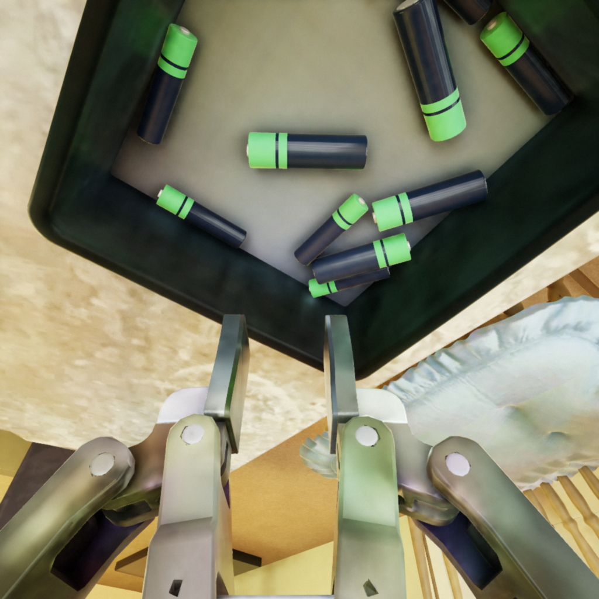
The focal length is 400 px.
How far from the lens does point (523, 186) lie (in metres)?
0.167

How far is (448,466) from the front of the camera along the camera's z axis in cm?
8.5

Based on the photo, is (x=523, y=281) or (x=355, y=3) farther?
(x=523, y=281)

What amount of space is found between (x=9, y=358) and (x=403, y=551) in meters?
0.307

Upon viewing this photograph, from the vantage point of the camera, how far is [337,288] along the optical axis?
0.215 metres

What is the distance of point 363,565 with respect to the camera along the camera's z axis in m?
0.068

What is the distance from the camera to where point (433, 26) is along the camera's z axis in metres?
0.135

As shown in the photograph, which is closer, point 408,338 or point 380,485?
point 380,485

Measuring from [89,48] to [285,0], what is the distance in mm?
71

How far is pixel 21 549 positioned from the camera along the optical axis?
0.241ft

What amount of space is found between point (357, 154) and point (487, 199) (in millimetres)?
66

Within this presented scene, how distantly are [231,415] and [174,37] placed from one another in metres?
0.130

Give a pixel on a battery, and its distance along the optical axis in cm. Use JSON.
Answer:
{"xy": [321, 147], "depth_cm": 16.2}

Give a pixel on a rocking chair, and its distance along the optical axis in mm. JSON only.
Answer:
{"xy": [592, 560], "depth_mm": 608}

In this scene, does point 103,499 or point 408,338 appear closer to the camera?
point 103,499

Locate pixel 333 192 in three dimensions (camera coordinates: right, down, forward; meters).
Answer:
(0.016, -0.051, 0.189)

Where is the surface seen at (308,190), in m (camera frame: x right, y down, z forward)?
(0.004, -0.052, 0.189)

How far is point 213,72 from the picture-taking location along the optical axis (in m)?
0.156

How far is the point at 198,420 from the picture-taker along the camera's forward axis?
0.306 ft
